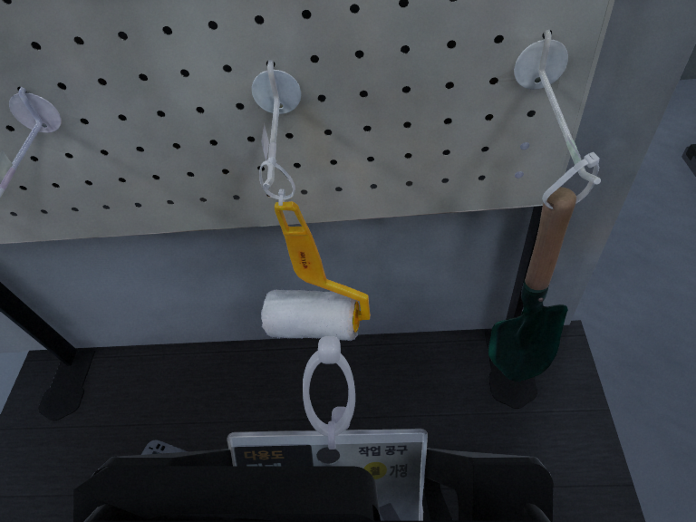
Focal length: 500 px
(1) Please report the distance between the lens and pixel <225, 362>.
1) 13.0in
2) 53.1in
3) 26.2in
4) 107.6in
Solution: 3
(2) Give the depth of the green trowel at <524, 353> relative to the camera.
1) 27.4in
2) 44.4in
3) 71.8in
4) 16.9in
Solution: 4
(3) Pixel <141, 89> is how far from the camera?
1) 79.9in
2) 13.4in
3) 24.3in
4) 44.1in
Solution: 2
(4) Compute the norm of the vector from pixel <584, 313> to the green trowel at <524, 353>.
1) 134.2in
2) 215.6in
3) 52.0in
4) 83.6in
Solution: 3
(5) Depth estimate for the paint roller at <286, 318>, please.
1) 16.3in
2) 28.8in
Solution: 1
(6) If you measured from the camera, would pixel <611, 222> or pixel <598, 149> be closer?
1) pixel <598, 149>
2) pixel <611, 222>
Solution: 1
(7) I want to know how far pixel <28, 300> is from the camera.
1) 16.0in
2) 24.1in
3) 36.3in
4) 54.8in
Solution: 2
